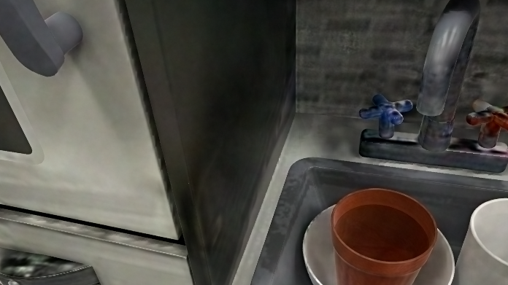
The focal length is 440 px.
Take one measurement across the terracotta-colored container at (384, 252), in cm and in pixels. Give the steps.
True size ≈ 6.8 cm
Opposite edges: (330, 225), (419, 269)
Size in pixels = sqrt((419 - 330)^2 + (269 - 225)^2) = 99 px
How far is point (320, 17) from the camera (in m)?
0.427
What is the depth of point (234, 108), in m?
0.284
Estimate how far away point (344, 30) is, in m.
0.427
